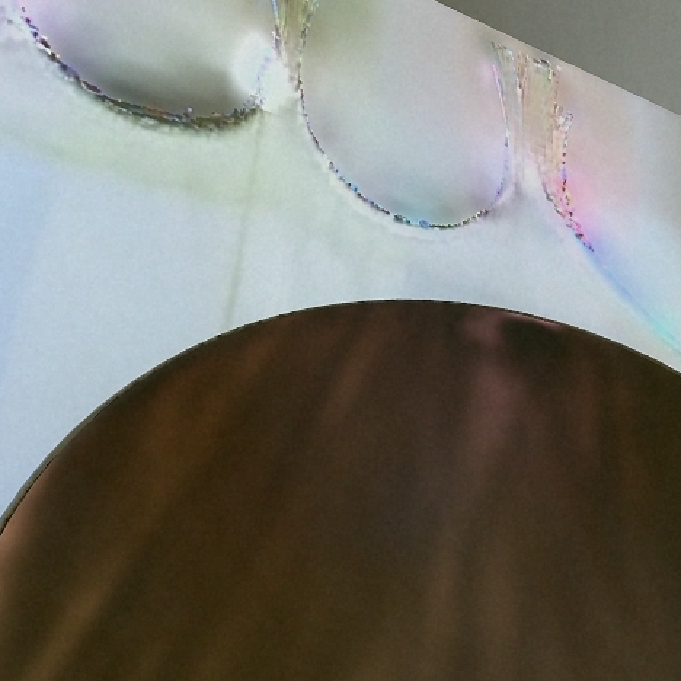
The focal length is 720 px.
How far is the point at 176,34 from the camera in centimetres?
27.8

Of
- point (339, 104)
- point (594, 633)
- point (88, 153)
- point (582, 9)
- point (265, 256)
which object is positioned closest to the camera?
point (594, 633)

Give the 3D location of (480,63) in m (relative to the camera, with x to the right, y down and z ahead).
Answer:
(0.068, -0.134, 0.353)

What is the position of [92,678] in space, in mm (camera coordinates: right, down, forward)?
(-24, 32, 69)

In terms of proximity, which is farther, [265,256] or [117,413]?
[265,256]

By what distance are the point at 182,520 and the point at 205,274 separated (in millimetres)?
185

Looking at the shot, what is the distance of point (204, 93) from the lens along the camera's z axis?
277 millimetres

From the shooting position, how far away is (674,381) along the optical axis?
100 mm

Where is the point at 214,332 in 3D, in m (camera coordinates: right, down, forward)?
(-0.045, -0.003, 0.256)

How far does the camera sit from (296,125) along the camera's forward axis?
0.959 feet

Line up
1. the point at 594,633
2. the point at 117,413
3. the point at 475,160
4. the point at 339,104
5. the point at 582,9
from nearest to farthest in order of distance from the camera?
the point at 594,633
the point at 117,413
the point at 339,104
the point at 475,160
the point at 582,9

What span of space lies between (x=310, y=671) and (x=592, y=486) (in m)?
0.04

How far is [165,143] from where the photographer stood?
0.26 meters

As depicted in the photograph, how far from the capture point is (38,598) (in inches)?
2.95

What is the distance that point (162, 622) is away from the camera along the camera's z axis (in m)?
0.07

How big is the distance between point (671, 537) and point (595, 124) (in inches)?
13.52

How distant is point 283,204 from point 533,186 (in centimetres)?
13.4

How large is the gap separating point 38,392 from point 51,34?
12.8 cm

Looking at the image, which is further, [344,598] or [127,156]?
[127,156]

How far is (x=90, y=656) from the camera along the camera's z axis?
70mm

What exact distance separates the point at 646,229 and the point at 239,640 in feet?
1.19

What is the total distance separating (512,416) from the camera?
0.10m
